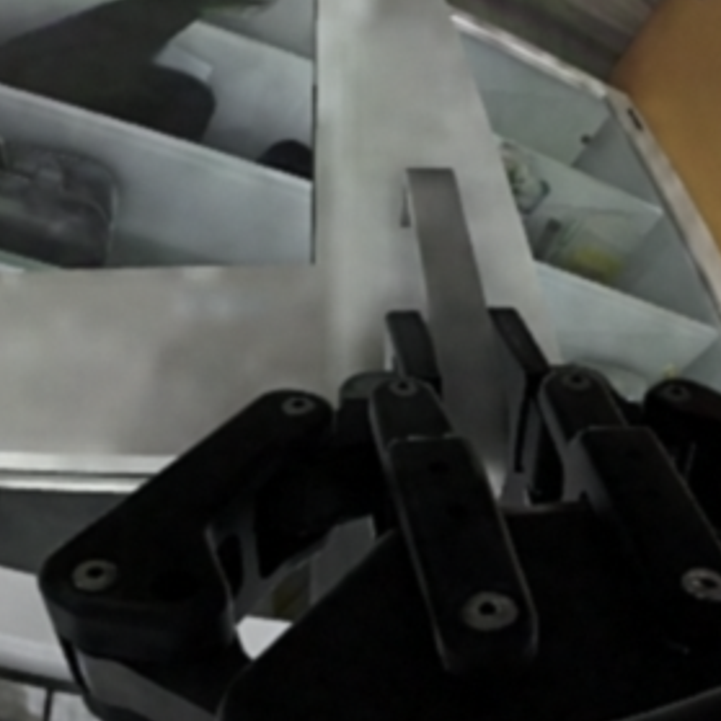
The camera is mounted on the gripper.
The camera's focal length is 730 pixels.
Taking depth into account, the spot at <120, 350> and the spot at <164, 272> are 3.0cm apart.
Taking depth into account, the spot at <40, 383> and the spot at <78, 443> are 2.3cm apart.
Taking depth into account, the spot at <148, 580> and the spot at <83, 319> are 12.3cm apart.
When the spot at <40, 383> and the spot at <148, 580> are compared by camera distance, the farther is the spot at <40, 383>.
